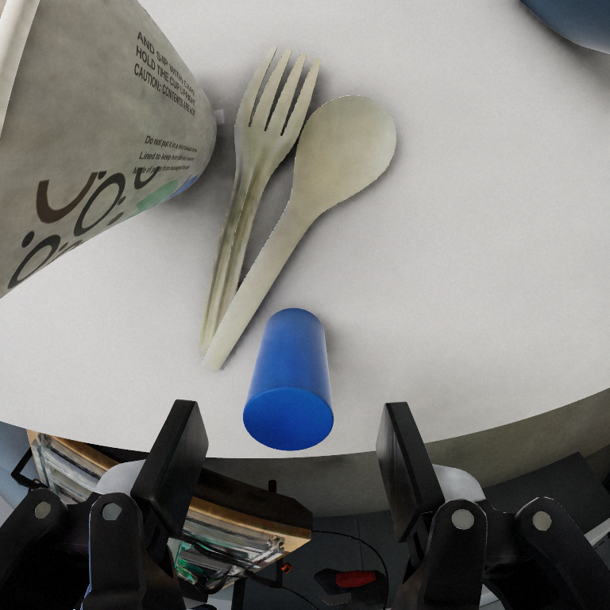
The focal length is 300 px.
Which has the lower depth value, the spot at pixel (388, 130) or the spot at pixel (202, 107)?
The spot at pixel (202, 107) is the nearer one.
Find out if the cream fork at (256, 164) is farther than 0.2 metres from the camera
no
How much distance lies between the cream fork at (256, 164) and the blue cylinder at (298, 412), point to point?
0.093 metres or so.
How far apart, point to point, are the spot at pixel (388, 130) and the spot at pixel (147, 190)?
Looks like 0.089 metres.
